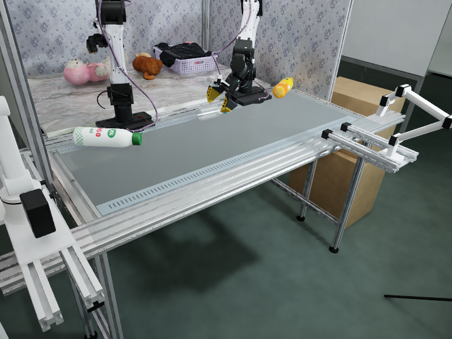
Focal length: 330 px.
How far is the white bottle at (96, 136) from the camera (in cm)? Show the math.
Actual size ≈ 18.7 cm
Edge pixels: (73, 135), (131, 138)
Size in pixels = √((131 − 73)² + (138 − 135)²) = 58 px
Depth = focal length × actual size ÷ size in pixels = 330 × 18.7 ÷ 58 = 106.4 cm
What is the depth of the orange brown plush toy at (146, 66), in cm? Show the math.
Actual size ≈ 16.2 cm
Edge pixels: (133, 60), (159, 72)
Size in pixels = √((159 − 133)² + (72 − 60)²) = 29 px
Depth = focal length × actual size ÷ size in pixels = 330 × 16.2 ÷ 29 = 184.3 cm
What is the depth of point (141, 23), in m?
1.937
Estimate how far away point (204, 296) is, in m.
1.563
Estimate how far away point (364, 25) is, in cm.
241.7
